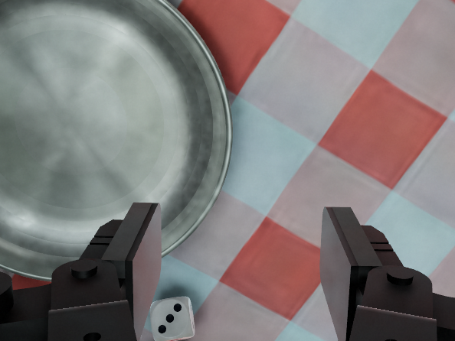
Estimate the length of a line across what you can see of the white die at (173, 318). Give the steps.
Actual size ≈ 1.9 cm
Edge pixels: (151, 322), (192, 316)
Size in the image = √((192 - 151)² + (322 - 316)²) = 41 px
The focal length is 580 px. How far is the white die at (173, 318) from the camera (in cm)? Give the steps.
Distance from the camera = focal length · actual size / size in the image = 580 · 1.9 / 41 = 26.9 cm
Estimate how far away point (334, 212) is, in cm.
14.7
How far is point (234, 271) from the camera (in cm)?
26.9
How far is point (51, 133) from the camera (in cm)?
24.9
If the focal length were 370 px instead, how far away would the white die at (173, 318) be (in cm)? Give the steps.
Distance from the camera = focal length · actual size / size in the image = 370 · 1.9 / 41 = 17.1 cm
